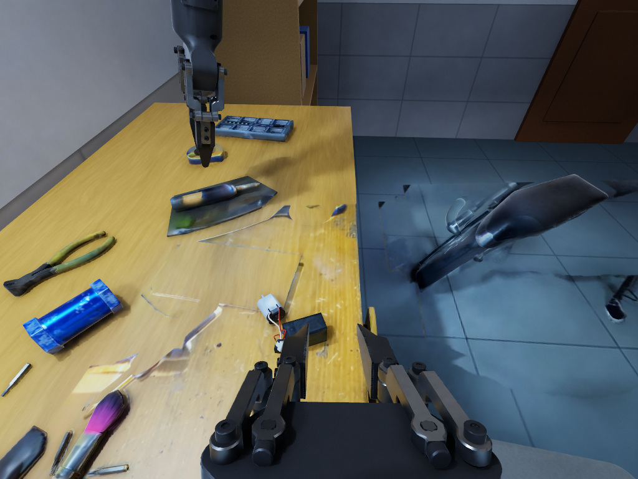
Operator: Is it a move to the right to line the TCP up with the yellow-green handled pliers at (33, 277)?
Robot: nope
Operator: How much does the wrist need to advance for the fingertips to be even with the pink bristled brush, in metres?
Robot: 0.016
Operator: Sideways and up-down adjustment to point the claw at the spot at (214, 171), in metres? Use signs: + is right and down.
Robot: (-0.190, -0.124)
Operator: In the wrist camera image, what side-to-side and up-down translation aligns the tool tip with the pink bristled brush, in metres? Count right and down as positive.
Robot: (-0.174, +0.080)
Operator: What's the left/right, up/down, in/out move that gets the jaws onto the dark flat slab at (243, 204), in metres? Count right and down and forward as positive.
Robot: (-0.120, -0.071, +0.254)
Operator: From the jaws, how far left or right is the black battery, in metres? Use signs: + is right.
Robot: -0.012
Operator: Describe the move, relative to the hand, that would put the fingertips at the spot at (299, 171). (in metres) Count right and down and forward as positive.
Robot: (-0.042, -0.123, +0.338)
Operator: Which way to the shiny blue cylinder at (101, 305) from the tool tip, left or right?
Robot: left
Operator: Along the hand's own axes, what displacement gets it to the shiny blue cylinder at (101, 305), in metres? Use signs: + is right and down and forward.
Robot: (-0.222, +0.019, +0.087)
